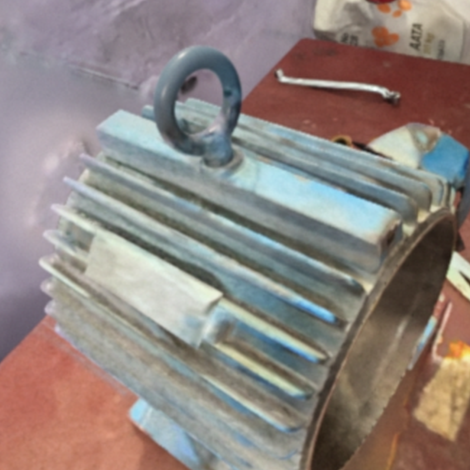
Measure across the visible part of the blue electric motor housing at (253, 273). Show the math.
Physical size: about 25.5 cm
Endpoints: (81, 172), (412, 367)
Size in the image = sqrt((412 - 81)^2 + (367 - 172)^2) = 384 px
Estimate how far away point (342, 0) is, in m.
1.30
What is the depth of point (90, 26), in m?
0.81
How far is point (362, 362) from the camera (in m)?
0.34
